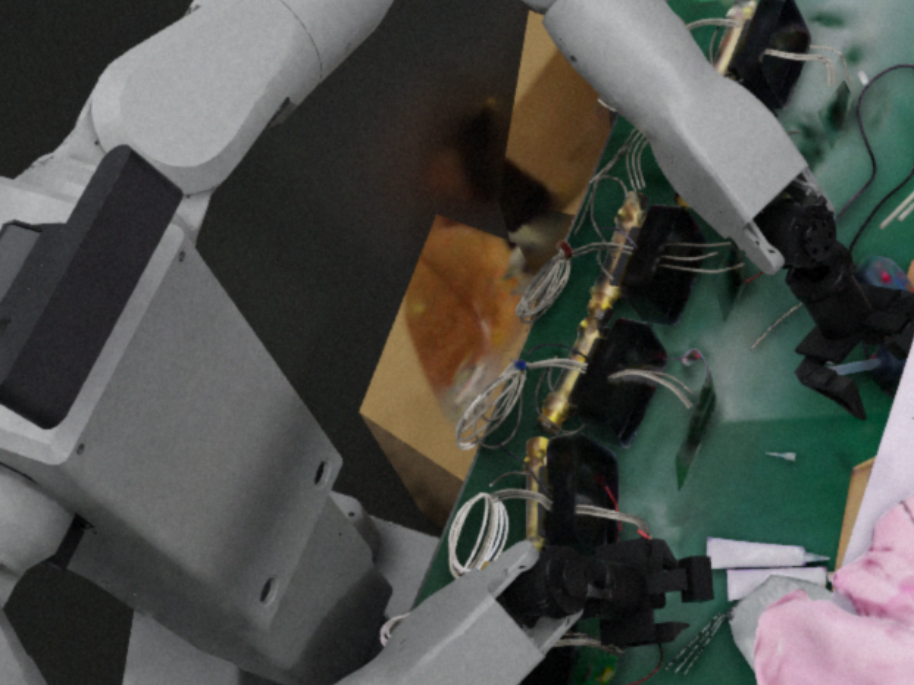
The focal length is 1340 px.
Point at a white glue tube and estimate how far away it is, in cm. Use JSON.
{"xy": [722, 549], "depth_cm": 153.6}
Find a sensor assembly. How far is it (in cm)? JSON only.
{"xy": [781, 61], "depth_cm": 176.3}
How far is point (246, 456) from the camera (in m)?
1.089
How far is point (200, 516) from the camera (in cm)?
104.5
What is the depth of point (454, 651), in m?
1.203
